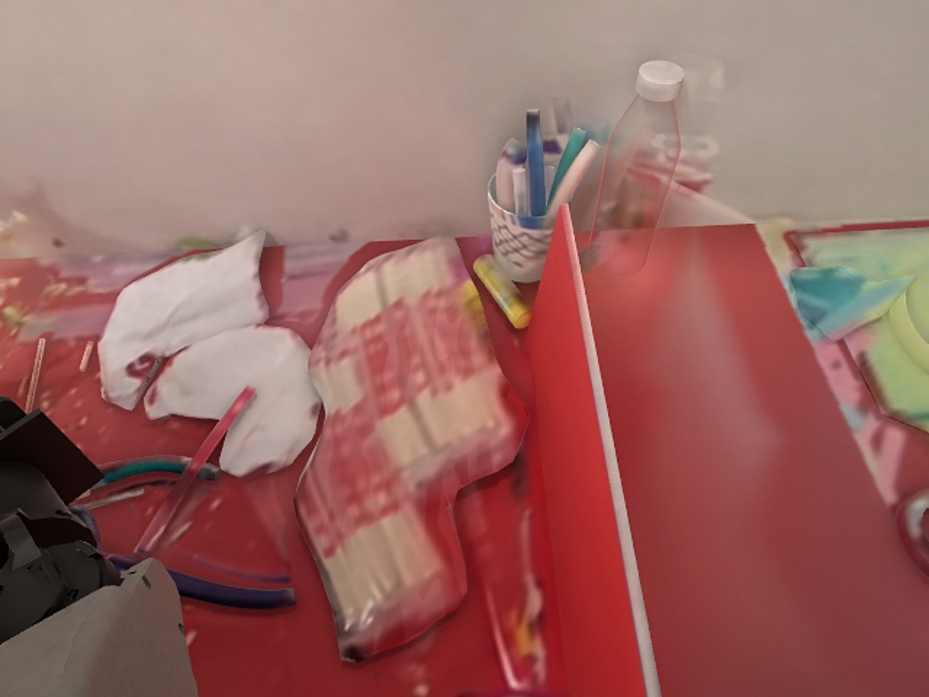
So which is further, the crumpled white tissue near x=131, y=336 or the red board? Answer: the crumpled white tissue
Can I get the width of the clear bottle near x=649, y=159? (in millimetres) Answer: 57 mm
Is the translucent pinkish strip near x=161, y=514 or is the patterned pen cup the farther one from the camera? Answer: the patterned pen cup
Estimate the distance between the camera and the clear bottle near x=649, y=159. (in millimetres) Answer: 522 mm
